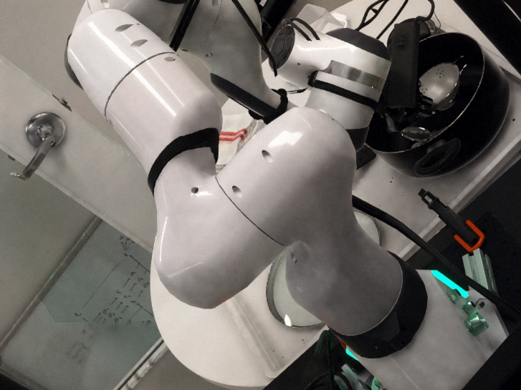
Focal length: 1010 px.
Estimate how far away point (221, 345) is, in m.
1.883
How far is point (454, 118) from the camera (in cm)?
174.3
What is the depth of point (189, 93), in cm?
109.0
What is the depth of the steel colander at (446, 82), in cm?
180.4
